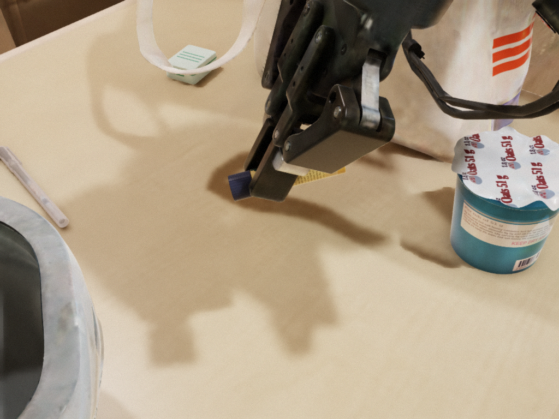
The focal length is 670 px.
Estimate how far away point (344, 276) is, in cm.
53.7
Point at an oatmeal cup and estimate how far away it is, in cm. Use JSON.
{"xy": [523, 211], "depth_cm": 48.4}
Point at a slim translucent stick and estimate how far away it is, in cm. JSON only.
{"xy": [52, 207], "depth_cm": 58.8}
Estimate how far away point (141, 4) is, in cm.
59.8
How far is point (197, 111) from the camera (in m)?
0.721
